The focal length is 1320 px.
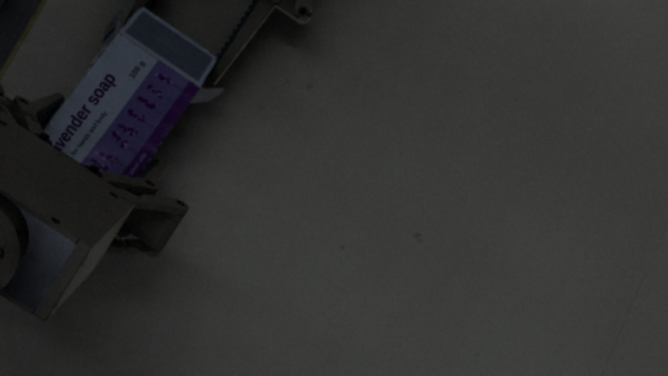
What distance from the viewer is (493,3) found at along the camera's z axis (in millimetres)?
823

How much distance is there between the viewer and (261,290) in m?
0.769

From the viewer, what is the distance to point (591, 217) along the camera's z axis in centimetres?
81.1

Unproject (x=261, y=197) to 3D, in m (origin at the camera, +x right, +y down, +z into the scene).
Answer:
(-0.043, 0.006, 0.778)

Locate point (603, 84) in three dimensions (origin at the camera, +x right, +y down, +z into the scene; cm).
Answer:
(16.9, -6.5, 82.7)

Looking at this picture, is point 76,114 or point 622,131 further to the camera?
point 622,131

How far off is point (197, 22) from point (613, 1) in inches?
10.40

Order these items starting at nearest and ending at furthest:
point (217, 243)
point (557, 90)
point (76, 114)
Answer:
point (76, 114) → point (217, 243) → point (557, 90)

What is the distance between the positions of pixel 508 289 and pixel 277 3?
8.63 inches

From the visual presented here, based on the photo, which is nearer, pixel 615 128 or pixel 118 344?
pixel 118 344

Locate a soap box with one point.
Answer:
(128,67)

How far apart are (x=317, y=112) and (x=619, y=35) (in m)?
0.201

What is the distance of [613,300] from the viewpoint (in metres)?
0.805

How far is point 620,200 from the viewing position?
2.679 feet

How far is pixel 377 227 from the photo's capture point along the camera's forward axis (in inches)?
30.98

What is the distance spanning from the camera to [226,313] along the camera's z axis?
0.763 metres

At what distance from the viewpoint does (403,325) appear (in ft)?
2.559

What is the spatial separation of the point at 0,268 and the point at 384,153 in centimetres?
33.3
